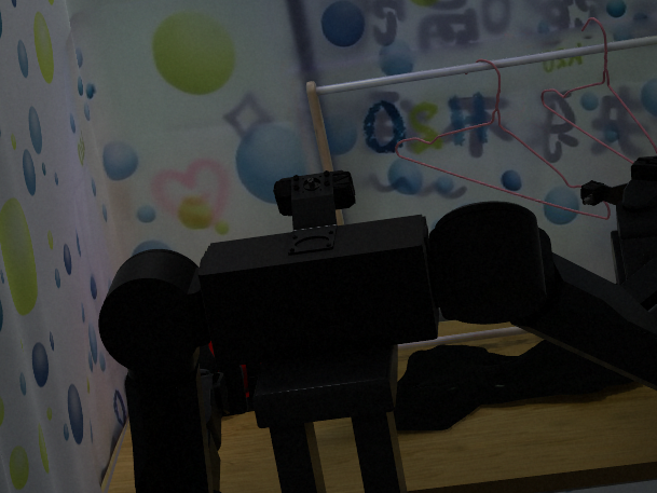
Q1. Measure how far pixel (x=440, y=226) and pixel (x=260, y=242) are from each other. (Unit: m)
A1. Around 0.21 m, point to point.

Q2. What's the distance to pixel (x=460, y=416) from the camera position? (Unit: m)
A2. Depth: 3.60 m.

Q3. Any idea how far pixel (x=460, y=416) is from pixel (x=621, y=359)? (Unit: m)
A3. It comes to 0.57 m.

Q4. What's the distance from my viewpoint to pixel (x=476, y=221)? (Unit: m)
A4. Close to 2.87 m.

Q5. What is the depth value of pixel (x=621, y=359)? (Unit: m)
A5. Close to 3.06 m.

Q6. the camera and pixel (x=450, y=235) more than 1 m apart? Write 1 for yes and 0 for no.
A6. 1

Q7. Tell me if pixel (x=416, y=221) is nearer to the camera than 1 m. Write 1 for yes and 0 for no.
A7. 0

